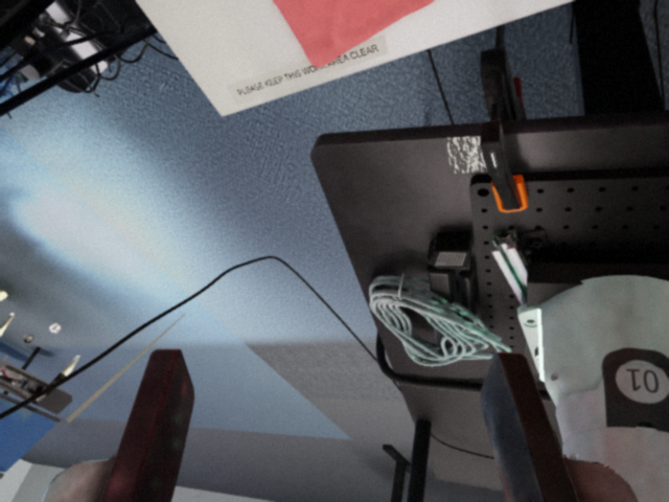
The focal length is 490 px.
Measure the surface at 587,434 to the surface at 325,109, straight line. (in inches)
roughly 46.4in
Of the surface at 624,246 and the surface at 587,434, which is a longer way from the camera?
The surface at 624,246 lies farther out.
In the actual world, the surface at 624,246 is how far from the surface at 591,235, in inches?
The distance is about 1.4in.
